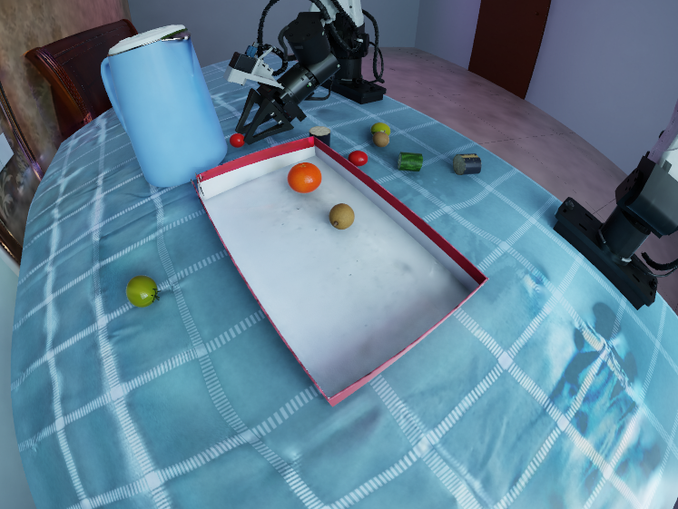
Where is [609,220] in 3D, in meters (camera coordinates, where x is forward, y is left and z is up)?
(0.278, -0.358, 0.045)

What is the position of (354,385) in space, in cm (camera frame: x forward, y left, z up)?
(19.6, -1.1, -9.2)

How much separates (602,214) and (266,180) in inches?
77.18

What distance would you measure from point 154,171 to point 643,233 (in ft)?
2.19

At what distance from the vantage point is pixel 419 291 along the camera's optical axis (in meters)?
0.28

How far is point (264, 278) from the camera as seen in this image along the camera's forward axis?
292 millimetres

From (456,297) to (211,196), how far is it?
1.072 ft

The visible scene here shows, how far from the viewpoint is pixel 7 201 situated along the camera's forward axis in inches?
18.74

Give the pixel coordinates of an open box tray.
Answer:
[391, 270]

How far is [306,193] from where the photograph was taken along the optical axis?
0.38 m

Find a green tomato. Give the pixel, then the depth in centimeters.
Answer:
[140,286], 24.8 centimeters

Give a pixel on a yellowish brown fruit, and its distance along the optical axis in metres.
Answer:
(339, 220), 0.313 metres

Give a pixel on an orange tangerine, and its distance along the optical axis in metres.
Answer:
[300, 176], 0.346 metres

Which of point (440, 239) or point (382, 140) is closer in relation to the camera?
point (440, 239)

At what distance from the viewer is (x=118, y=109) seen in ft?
1.17

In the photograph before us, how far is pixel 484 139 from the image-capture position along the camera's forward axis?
1744mm

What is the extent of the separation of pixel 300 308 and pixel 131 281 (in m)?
0.18

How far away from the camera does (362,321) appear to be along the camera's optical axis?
10.37 inches

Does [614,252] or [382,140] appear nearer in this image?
[614,252]

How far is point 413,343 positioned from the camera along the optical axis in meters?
0.22

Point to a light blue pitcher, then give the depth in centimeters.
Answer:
[184, 132], 34.8 centimeters

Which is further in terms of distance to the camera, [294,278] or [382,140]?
[382,140]
